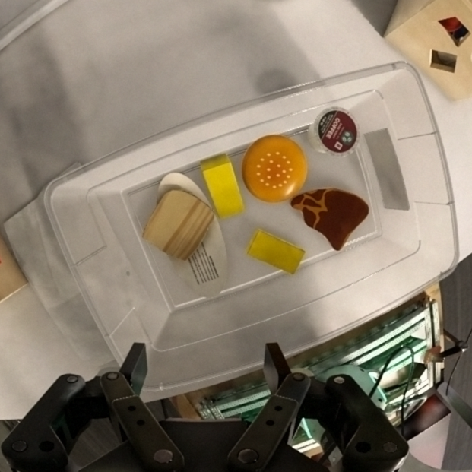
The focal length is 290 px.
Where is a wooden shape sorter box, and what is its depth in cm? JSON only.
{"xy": [417, 18], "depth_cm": 20.8}
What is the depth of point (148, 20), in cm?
28.7
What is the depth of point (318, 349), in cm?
48.1
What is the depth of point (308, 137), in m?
0.29
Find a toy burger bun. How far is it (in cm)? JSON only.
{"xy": [282, 171], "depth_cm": 29.0}
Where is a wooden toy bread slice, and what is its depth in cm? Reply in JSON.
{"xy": [163, 230], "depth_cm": 30.9}
